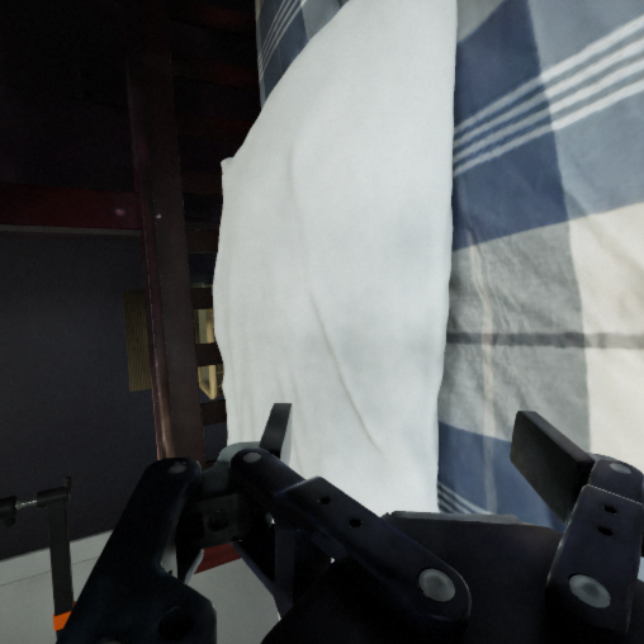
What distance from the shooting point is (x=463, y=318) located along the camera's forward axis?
349 mm

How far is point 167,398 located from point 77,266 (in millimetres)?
1427

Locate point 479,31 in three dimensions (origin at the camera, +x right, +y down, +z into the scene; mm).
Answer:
(117, -216, 296)

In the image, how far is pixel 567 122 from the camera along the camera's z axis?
25.2 cm

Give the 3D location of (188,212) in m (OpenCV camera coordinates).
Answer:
(-0.517, -0.423, 1.535)

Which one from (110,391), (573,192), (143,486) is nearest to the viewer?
(143,486)

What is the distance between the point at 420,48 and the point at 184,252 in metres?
0.47

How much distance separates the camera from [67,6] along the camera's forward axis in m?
1.37

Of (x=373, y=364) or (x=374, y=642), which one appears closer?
(x=374, y=642)

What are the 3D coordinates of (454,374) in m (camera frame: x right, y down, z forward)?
(0.118, 0.047, 0.355)

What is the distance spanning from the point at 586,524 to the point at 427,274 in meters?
0.27

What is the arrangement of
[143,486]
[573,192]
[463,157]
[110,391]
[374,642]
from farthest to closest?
[110,391] > [463,157] > [573,192] > [143,486] > [374,642]

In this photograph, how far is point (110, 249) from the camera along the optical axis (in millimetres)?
1796

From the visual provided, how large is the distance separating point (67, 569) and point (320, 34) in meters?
0.81

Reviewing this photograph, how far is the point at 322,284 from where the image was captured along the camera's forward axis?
343mm

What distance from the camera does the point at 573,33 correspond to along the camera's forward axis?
239 millimetres

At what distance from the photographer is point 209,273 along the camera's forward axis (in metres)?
2.00

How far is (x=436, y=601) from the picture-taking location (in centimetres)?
6.2

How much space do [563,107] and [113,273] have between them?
1898 millimetres

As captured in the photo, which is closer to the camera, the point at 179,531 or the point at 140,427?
the point at 179,531

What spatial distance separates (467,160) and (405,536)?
0.31 metres

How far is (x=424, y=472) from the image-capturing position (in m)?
0.34

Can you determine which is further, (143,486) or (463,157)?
(463,157)
